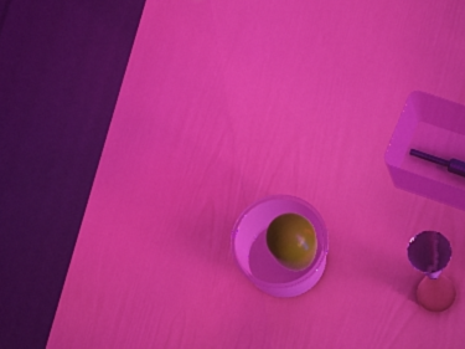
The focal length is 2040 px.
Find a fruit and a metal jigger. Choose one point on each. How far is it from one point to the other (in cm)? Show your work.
Fruit: at (288, 242), depth ≈ 230.7 cm
Metal jigger: at (435, 298), depth ≈ 233.4 cm
Offset across the image ≈ 18.3 cm
Depth offset = 233.4 − 230.7 = 2.7 cm
Distance = √(offset across the image² + depth offset²) = √(18.3² + 2.7²) = 18.5 cm
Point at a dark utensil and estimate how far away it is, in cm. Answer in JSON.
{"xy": [453, 165], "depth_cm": 240.4}
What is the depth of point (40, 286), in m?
3.26
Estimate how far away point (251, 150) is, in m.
2.47
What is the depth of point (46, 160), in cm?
334.2
